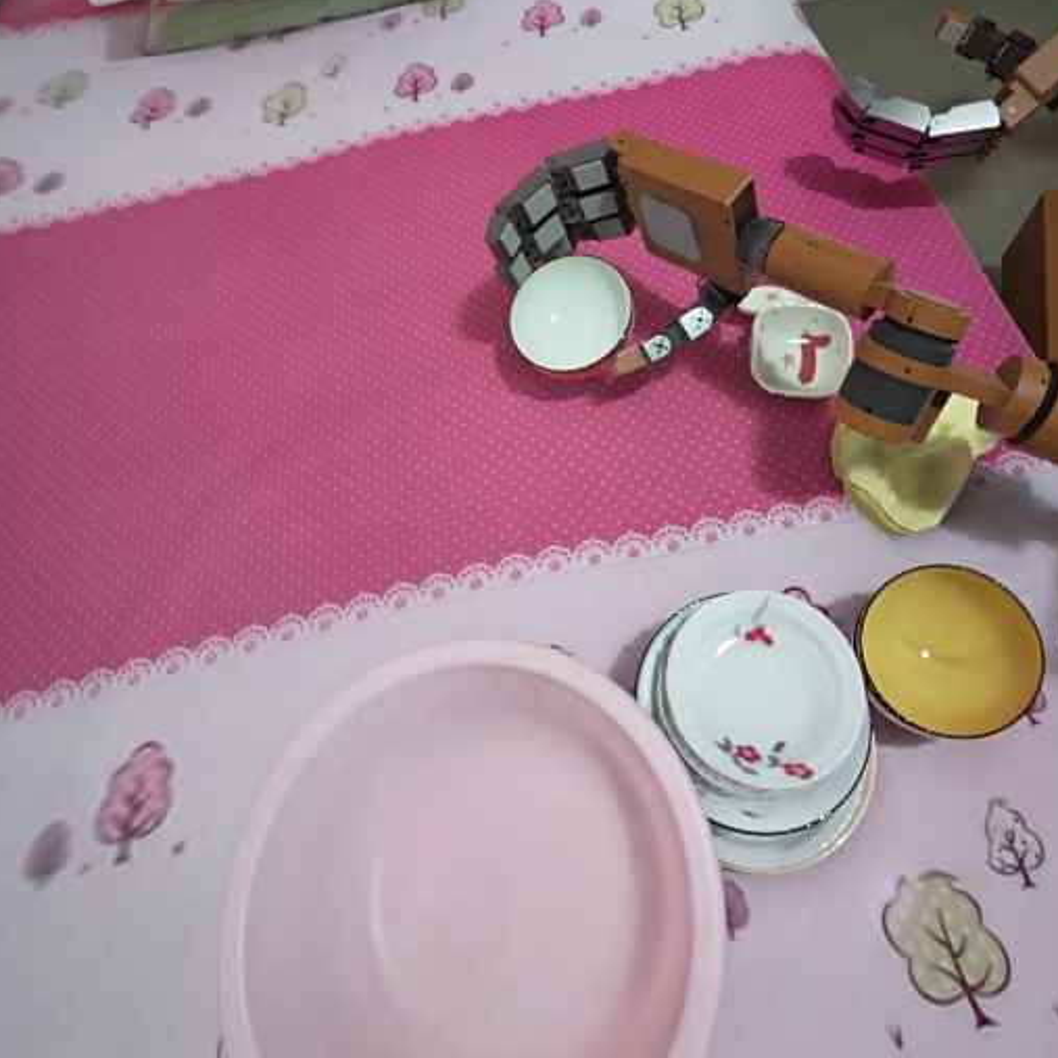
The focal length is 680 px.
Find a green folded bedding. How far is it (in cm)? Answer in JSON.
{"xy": [195, 32], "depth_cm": 109.6}
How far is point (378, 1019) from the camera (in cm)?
51.2
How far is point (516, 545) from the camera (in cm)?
68.5
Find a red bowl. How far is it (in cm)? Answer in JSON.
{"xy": [545, 322], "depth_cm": 74.7}
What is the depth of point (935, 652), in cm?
58.0
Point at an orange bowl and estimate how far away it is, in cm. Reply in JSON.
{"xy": [942, 677], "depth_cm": 57.0}
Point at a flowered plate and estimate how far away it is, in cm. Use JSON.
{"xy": [735, 679], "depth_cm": 50.5}
